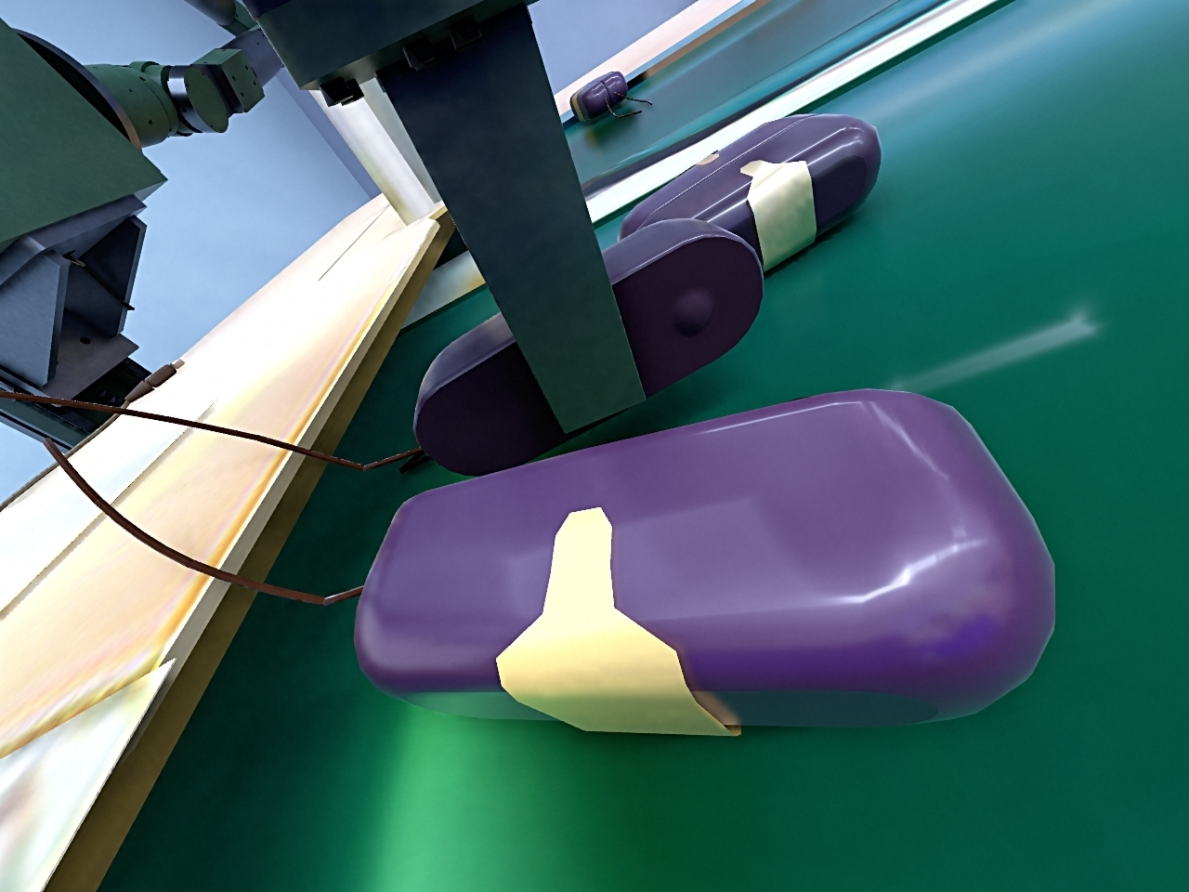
[request] Quick one: the white post at pixel column 357, row 115 or the purple plastic gadget at pixel column 768, row 563, which is farther out from the camera?
A. the purple plastic gadget B. the white post
[reply] B. the white post
[request] Measure the width of the purple plastic gadget at pixel column 768, row 563 from the image.
A. 19 mm B. 40 mm
[reply] B. 40 mm
[request] Give the true size of the purple plastic gadget at pixel column 768, row 563 along its longest axis.
A. 86 mm B. 52 mm
[reply] A. 86 mm
